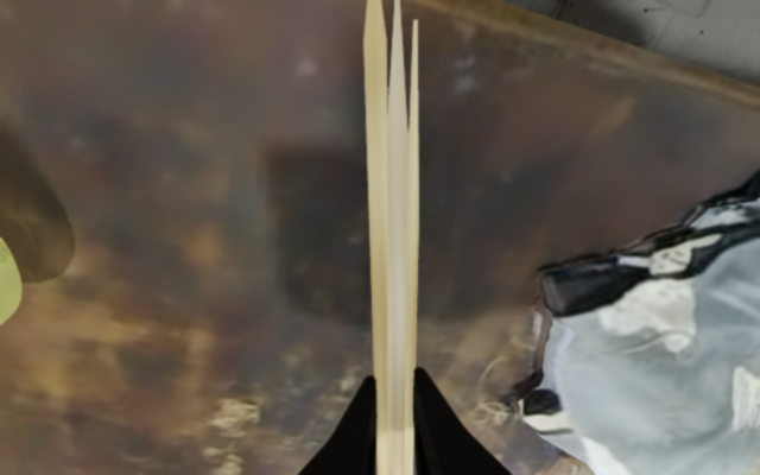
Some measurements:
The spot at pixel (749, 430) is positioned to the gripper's right.
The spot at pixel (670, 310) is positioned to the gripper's right.
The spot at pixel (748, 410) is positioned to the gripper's right.
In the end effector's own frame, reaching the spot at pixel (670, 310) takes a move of 3.9 inches to the right, 0.5 inches up and 1.0 inches forward.
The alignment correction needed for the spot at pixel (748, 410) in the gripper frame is 5.1 inches to the right and 0.9 inches down.
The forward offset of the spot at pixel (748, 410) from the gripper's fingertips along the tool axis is 0.6 inches.
